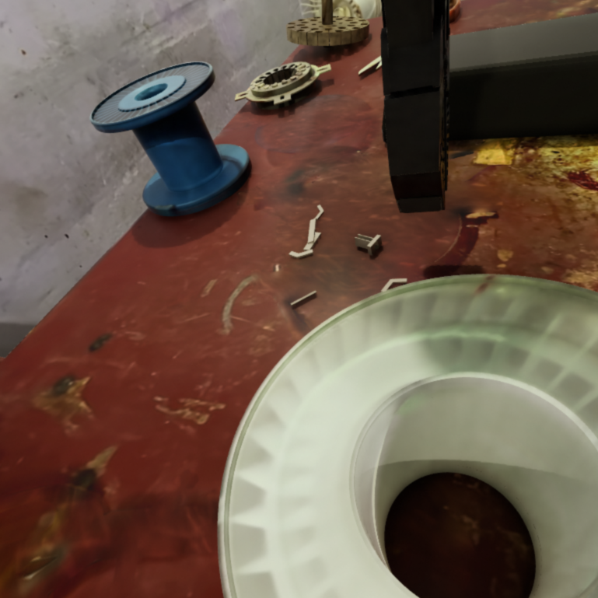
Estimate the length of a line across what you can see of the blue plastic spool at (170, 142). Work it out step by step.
Real size: about 16.3 cm
Edge pixels: (143, 76), (199, 211)
Size in the image = sqrt((199 - 143)^2 + (211 - 76)^2) = 146 px
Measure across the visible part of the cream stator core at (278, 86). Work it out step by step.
Real size: about 12.5 cm
Edge pixels: (245, 98), (331, 70)
Size in the image = sqrt((331 - 245)^2 + (98 - 70)^2) = 90 px
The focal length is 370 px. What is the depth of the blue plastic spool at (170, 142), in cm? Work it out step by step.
Depth = focal length * real size / size in the image = 370 * 16.3 / 146 = 41.3 cm
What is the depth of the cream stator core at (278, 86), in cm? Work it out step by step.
Depth = focal length * real size / size in the image = 370 * 12.5 / 90 = 51.4 cm
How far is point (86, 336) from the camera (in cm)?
32.0
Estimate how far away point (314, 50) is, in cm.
63.6
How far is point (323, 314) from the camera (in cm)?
26.9
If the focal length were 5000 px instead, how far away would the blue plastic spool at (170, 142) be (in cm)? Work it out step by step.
Depth = focal length * real size / size in the image = 5000 * 16.3 / 146 = 558.2 cm
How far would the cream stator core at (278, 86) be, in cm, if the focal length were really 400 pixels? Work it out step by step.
Depth = focal length * real size / size in the image = 400 * 12.5 / 90 = 55.6 cm
